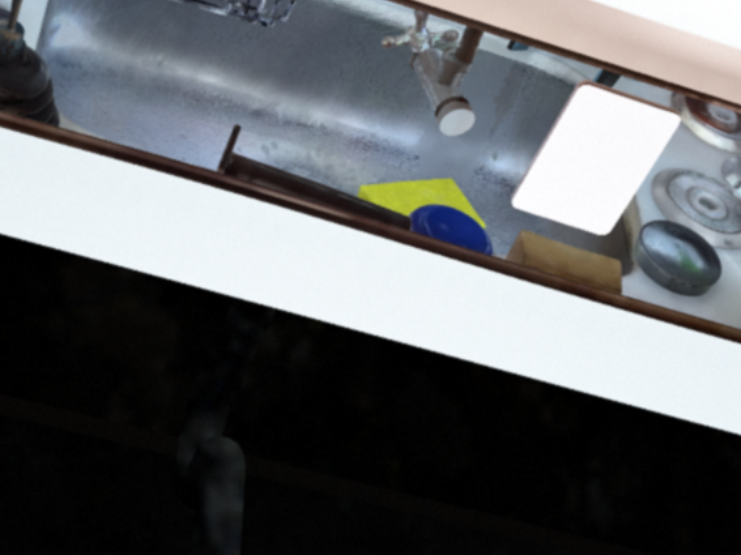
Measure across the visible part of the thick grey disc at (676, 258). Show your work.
Real size ≈ 8.0 cm
Edge pixels: (639, 233), (714, 283)
Apparent size = √((714 - 639)² + (283 - 233)²) = 90 px
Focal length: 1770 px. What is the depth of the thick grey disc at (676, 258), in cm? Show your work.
Distance = focal length × real size / apparent size = 1770 × 8.0 / 90 = 157.3 cm
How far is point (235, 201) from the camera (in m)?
1.322
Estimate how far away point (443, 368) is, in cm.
217.2
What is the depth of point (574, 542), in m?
2.510
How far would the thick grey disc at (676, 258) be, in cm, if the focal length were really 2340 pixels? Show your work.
Distance = focal length × real size / apparent size = 2340 × 8.0 / 90 = 208.0 cm
